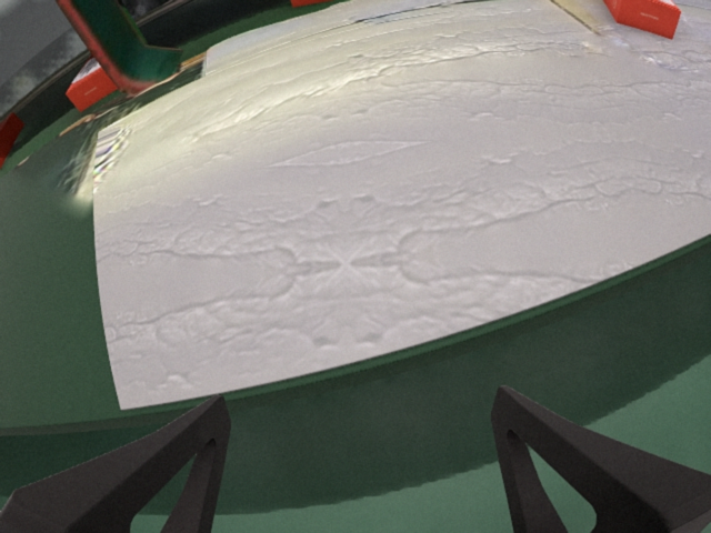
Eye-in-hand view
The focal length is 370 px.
front-most of the surface at <184, 452>, the red box at <637, 14>: surface at <184, 452>
est. distance the surface at <520, 398> to the red box at <637, 14> (cm): 53.2
the surface at <520, 509> camera range (cm): 8.2
the surface at <103, 83> range from camera (cm): 47.0
proximity winner the surface at <520, 398> vs the surface at <672, 505>: surface at <672, 505>
